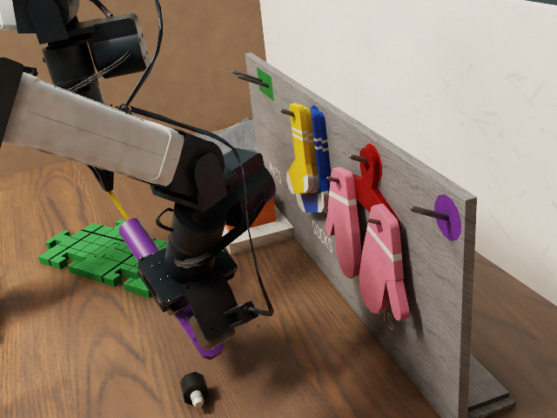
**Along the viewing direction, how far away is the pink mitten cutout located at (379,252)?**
~71.3 cm

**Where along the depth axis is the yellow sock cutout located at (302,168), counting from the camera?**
~86.1 cm

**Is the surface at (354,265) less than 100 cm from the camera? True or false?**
true

